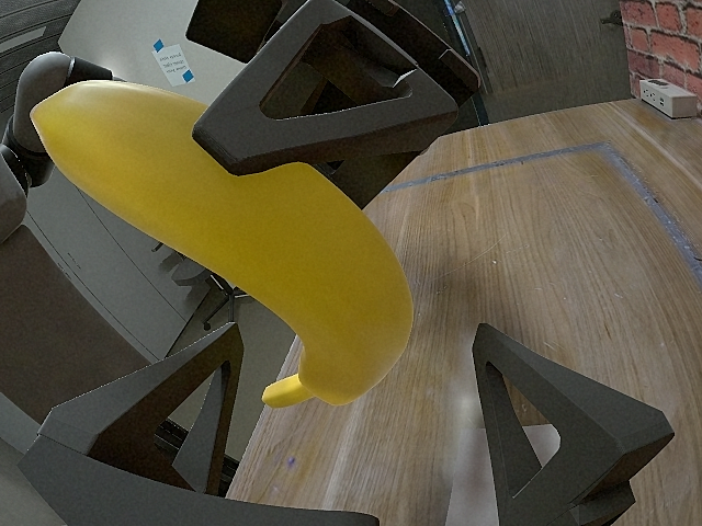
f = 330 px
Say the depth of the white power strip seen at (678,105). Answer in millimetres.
342
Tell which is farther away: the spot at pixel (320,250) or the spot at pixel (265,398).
spot at pixel (265,398)
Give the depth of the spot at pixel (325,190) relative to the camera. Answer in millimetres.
72
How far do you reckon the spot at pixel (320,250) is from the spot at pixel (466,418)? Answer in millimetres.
224
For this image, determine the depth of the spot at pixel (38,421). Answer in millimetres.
221
